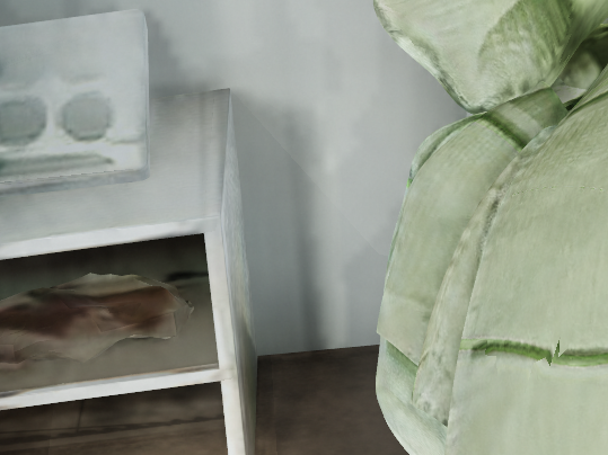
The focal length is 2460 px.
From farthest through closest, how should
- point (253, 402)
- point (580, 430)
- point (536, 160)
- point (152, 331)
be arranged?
point (253, 402) > point (152, 331) > point (536, 160) > point (580, 430)

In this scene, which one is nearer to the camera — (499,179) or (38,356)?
(499,179)

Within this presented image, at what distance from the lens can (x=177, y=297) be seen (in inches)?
84.89

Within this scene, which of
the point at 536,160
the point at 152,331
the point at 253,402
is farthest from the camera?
the point at 253,402

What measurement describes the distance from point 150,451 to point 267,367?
7.00 inches

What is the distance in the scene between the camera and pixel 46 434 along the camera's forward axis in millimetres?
2300

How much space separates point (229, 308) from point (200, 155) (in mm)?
160

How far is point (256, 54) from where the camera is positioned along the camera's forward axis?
228.0cm

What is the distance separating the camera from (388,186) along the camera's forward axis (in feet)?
7.675

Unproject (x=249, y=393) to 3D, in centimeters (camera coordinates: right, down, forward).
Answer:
(-4.9, 15.1, 223.6)

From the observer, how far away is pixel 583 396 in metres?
0.656

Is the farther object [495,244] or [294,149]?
[294,149]

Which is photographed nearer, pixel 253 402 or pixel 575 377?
pixel 575 377

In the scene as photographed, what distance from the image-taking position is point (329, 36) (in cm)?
227.6

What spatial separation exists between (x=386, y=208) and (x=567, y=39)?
5.292ft

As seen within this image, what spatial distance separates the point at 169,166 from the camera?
2.143 metres

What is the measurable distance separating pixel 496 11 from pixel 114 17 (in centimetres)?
154.3

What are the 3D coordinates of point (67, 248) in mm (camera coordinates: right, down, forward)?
(-196, 17, 2040)

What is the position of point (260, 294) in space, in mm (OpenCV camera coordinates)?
(-43, 65, 2378)

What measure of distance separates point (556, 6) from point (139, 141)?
1.426 m

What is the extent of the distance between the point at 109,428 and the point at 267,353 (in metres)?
0.191

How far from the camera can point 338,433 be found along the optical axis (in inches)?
88.92

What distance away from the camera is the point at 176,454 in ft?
7.373
